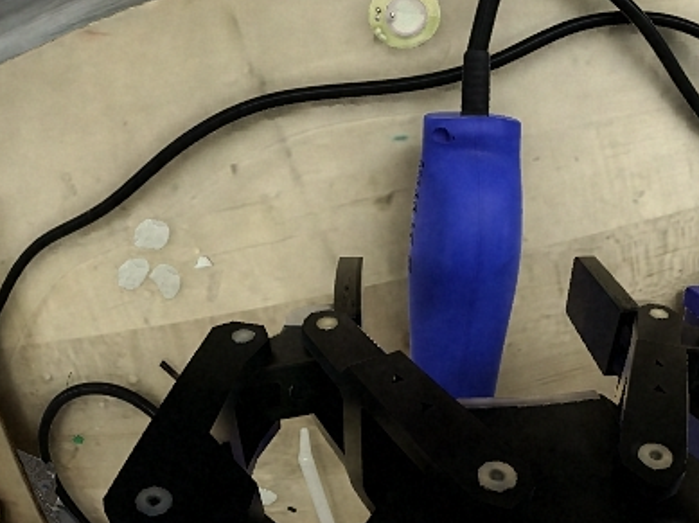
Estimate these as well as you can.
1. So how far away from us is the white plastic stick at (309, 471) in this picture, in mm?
236 mm.
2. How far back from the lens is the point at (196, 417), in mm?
87 mm.
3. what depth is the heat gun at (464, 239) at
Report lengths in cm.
14.8 cm.
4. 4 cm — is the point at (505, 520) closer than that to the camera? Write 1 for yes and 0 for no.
0
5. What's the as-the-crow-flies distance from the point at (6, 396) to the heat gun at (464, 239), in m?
0.268 m.
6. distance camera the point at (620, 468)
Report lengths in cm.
6.8 cm.
